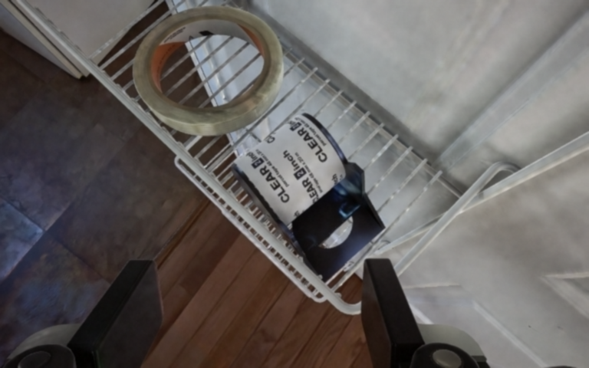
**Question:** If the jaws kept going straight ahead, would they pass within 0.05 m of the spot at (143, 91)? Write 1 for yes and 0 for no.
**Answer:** 0

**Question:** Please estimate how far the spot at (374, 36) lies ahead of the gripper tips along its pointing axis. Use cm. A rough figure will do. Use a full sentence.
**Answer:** The remaining forward travel before the fingers are even with the spot at (374, 36) is 14 cm.

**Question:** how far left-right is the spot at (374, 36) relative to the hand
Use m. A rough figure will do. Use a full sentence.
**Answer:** The side offset from the fingertips to the spot at (374, 36) works out to 0.06 m right.

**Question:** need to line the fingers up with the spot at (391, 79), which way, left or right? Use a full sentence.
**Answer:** In this image, the spot at (391, 79) sits on the gripper's right.

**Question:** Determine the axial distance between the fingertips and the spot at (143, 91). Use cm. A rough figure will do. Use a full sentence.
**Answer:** The approach depth from the fingertips to the spot at (143, 91) is about 17 cm.

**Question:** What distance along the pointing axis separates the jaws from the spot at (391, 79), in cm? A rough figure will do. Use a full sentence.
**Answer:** In the gripper's forward direction, the gap from the tips to the spot at (391, 79) measures 15 cm.

